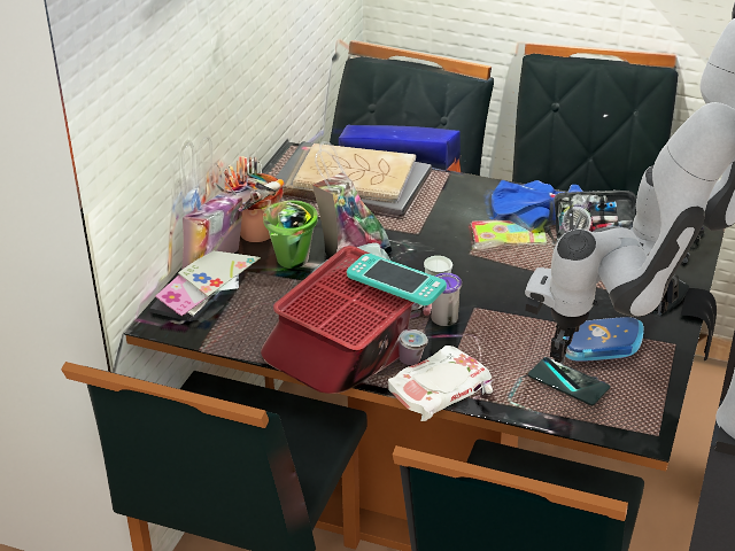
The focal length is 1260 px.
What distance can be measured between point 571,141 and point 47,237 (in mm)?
1632

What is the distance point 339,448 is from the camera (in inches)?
116.22

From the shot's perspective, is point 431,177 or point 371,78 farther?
point 371,78

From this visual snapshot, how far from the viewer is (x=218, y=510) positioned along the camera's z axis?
106.30 inches

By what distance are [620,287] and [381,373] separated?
59.5 centimetres

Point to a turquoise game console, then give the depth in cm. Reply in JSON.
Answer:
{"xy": [410, 278], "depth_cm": 268.0}

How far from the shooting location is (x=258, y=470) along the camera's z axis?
2510 millimetres

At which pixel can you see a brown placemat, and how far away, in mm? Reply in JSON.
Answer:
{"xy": [642, 395], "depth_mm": 2604}

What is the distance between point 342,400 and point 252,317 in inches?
39.48

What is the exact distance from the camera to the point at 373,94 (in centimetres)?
359.0

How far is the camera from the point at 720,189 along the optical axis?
2.535 meters

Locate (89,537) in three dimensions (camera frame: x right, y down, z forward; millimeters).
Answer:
(-703, 663, 3172)

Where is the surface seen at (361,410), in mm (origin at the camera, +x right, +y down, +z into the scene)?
(-15, 329, 3061)

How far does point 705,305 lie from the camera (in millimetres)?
2835

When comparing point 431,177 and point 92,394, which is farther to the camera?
point 431,177

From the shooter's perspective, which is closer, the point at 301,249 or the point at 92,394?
the point at 92,394

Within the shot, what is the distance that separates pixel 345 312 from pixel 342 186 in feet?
1.311

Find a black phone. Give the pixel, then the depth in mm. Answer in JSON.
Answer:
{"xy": [575, 387], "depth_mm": 2612}

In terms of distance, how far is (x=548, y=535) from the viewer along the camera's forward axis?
2.285m

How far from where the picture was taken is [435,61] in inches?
138.68
